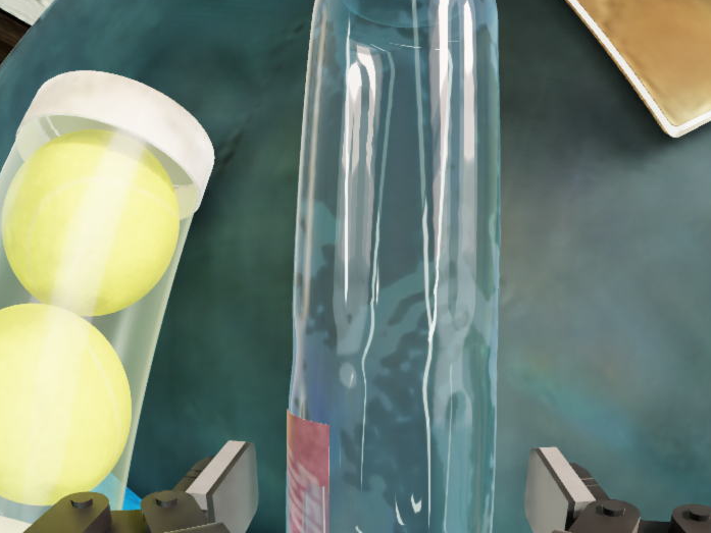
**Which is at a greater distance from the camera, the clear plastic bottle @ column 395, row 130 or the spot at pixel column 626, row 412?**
The spot at pixel column 626, row 412

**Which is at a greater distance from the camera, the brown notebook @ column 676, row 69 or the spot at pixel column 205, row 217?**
The spot at pixel column 205, row 217

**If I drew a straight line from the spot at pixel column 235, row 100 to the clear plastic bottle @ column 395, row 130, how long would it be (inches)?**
4.2in

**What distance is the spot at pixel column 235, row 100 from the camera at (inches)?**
8.2in

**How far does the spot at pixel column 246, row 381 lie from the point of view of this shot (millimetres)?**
195mm

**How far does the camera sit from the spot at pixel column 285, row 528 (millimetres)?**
185mm

